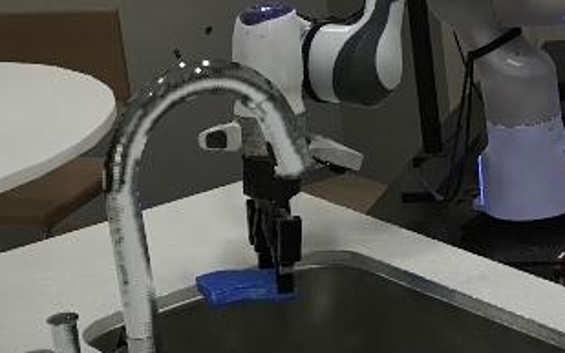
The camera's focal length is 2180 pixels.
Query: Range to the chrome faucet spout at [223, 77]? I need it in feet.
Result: The depth is 7.7 feet.
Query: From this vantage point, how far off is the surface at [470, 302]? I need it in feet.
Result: Depth: 8.8 feet.
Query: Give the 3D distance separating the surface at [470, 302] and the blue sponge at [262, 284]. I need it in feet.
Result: Around 0.8 feet.
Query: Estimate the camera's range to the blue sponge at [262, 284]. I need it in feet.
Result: Depth: 8.9 feet.
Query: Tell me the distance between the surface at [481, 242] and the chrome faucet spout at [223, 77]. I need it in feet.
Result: ~3.2 feet
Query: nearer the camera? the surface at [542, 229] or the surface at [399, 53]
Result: The surface at [399, 53], it seems.
